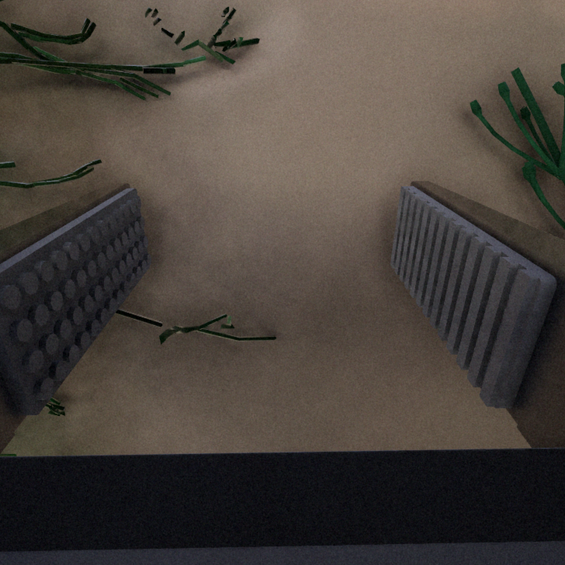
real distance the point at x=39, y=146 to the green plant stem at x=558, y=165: 15.7 centimetres
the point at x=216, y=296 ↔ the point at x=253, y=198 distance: 3.3 centimetres
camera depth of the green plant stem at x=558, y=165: 11.0 centimetres
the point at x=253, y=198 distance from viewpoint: 11.4 centimetres
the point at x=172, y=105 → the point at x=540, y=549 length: 12.6 centimetres
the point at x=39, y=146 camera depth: 11.0 centimetres
